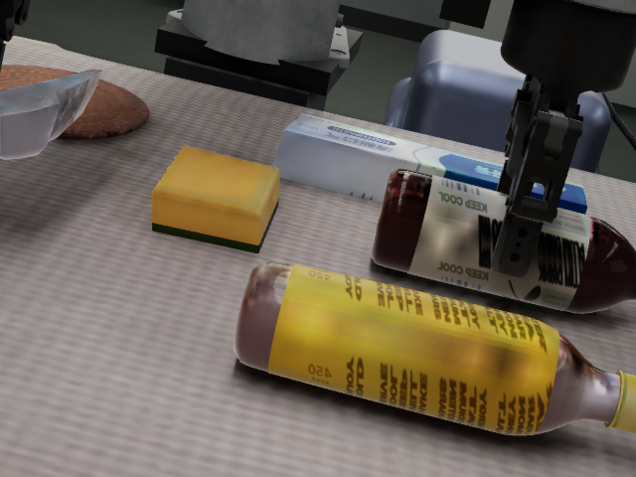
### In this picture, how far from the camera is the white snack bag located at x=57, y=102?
60.5 centimetres

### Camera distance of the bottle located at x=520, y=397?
51.9 centimetres

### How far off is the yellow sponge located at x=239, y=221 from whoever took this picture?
67.5 centimetres

